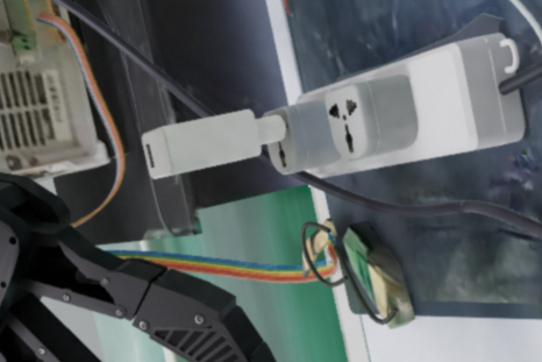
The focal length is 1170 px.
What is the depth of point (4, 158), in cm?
79.4
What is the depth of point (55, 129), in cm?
80.7
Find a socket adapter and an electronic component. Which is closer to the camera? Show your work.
Socket adapter: at (363, 134), depth ~ 56.1 cm
Electronic component: at (383, 269), depth ~ 68.2 cm
Compare the depths: 56.1 < 68.2
Answer: socket adapter
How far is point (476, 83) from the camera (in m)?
0.533
